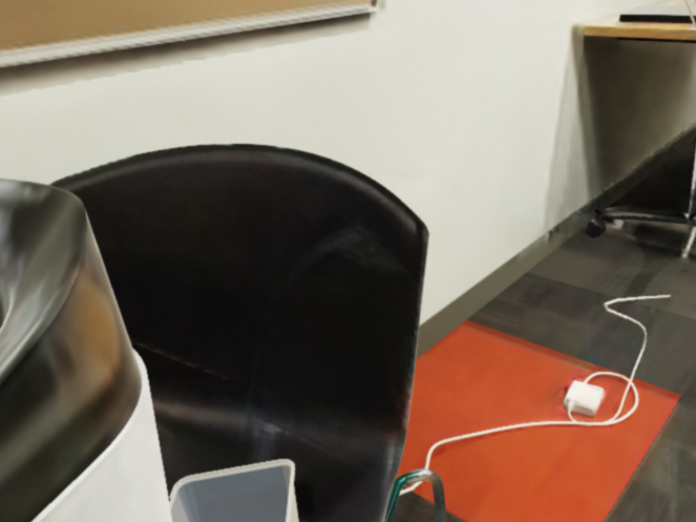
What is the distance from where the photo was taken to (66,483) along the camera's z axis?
0.153 meters

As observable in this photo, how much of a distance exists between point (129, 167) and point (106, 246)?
0.104 meters

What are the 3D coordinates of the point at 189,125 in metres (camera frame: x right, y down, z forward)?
(-0.255, -0.221, 1.088)

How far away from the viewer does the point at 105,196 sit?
817mm

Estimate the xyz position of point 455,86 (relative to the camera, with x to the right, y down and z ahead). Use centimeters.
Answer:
(26.6, -43.4, 164.5)

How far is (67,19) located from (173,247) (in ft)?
1.132

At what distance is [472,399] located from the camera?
1651mm

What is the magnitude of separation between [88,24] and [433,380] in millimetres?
1175

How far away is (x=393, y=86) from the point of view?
146.0 centimetres

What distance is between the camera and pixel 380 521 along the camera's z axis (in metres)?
0.718

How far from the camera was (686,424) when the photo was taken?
1525 mm

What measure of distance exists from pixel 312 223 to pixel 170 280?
209mm

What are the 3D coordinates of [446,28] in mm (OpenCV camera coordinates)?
(233, -549, 1558)

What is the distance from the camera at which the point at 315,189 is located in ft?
2.468

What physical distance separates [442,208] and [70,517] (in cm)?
162.7

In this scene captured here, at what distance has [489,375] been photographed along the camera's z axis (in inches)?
68.26

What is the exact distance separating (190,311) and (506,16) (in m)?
1.299

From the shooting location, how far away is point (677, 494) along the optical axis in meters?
1.348
